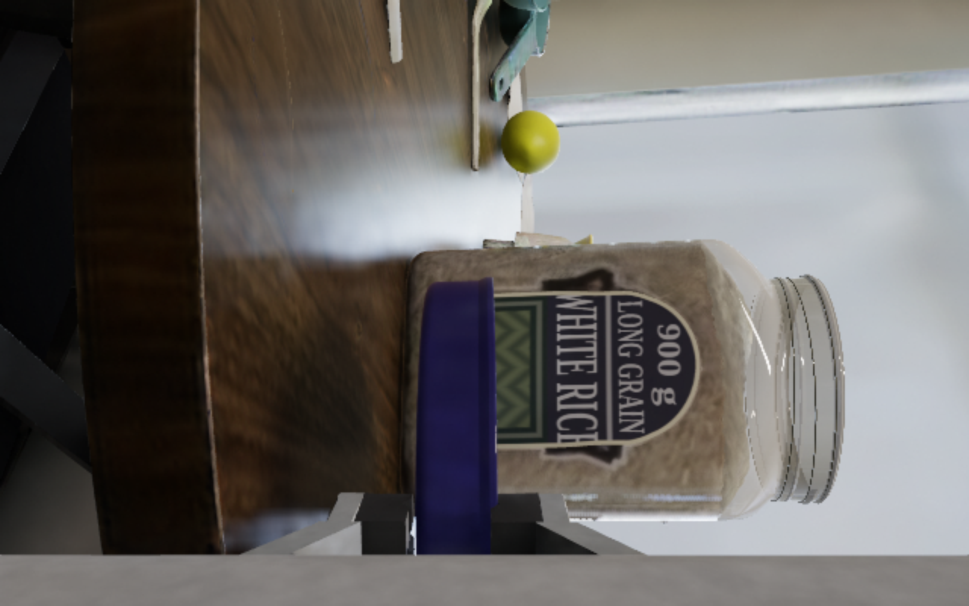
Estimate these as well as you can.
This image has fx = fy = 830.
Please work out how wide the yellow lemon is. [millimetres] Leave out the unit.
42
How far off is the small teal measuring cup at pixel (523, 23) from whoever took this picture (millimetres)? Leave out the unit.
601
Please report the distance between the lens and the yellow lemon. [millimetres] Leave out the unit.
587
